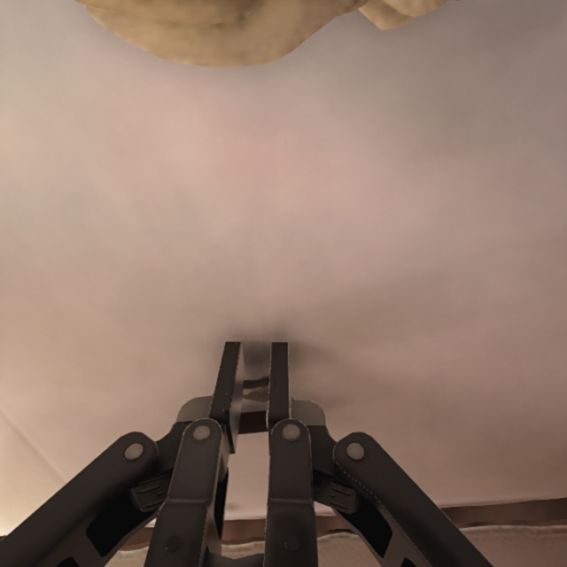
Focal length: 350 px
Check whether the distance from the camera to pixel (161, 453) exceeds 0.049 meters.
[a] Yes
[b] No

[a] Yes

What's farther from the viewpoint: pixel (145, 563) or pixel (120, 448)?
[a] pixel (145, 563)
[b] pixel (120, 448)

[b] pixel (120, 448)

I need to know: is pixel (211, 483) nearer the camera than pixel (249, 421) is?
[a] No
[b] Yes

[b] Yes

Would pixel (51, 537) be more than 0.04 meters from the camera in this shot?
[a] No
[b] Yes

[b] Yes

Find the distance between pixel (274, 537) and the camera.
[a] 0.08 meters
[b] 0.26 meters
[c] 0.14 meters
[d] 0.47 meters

[a] 0.08 meters

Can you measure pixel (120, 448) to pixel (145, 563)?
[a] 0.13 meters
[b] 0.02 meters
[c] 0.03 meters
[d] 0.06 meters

[c] 0.03 meters

